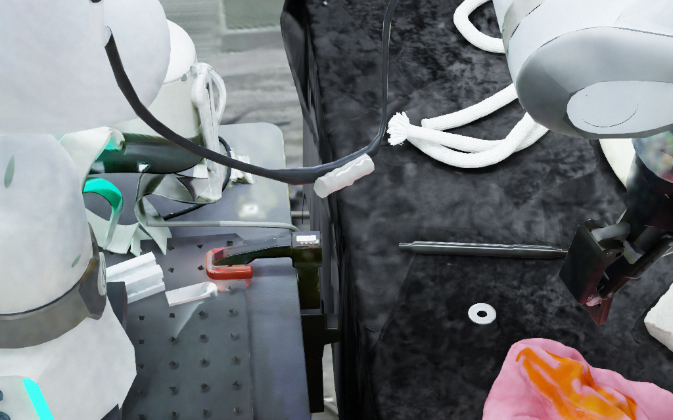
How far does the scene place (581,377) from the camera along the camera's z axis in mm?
1097

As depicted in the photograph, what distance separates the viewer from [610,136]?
87.4 centimetres

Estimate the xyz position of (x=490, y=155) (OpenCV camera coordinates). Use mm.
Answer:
(133, -47, 1335)

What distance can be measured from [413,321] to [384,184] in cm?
15.5

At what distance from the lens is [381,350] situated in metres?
1.21

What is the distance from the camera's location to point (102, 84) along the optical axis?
3.012 feet

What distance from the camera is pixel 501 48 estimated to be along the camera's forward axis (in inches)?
57.00

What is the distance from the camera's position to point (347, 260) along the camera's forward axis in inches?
50.72

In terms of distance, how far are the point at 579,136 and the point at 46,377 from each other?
0.44 m

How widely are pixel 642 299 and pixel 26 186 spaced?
51.5 centimetres

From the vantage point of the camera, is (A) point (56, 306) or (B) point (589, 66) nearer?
(B) point (589, 66)

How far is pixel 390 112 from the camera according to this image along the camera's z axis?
4.605 feet

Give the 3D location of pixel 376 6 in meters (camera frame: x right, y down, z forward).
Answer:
(0.039, -0.198, 1.504)

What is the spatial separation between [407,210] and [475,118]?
0.403 ft

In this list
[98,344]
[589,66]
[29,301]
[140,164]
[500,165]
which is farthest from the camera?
[500,165]

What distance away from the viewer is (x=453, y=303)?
49.18 inches

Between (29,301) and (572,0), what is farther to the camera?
(29,301)
